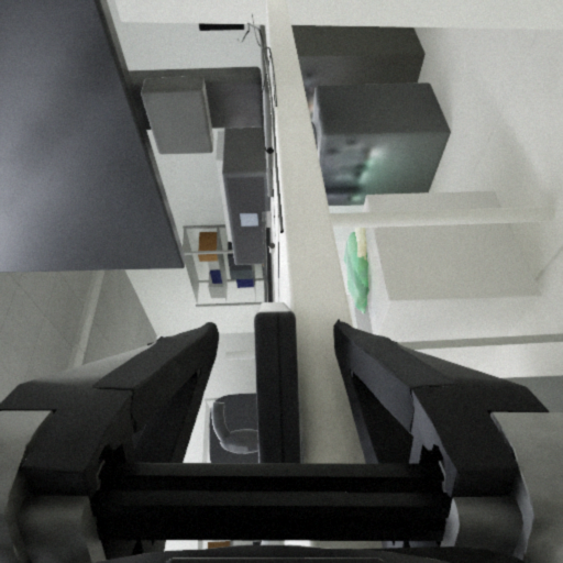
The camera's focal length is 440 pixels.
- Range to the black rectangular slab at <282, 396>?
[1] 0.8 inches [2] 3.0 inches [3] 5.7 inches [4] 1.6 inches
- 3
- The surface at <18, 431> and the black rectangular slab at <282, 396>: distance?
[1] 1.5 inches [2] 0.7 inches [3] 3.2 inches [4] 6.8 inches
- 3
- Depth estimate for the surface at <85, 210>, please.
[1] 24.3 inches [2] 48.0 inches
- 1
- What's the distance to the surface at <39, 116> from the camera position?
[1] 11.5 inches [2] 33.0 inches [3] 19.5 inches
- 3
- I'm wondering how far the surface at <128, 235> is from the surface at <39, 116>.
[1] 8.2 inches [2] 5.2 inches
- 1
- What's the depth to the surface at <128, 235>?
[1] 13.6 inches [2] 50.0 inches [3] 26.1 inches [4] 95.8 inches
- 3
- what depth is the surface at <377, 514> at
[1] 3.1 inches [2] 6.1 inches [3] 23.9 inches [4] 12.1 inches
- 1
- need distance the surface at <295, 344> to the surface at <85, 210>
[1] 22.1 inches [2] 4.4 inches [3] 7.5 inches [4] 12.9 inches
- 1
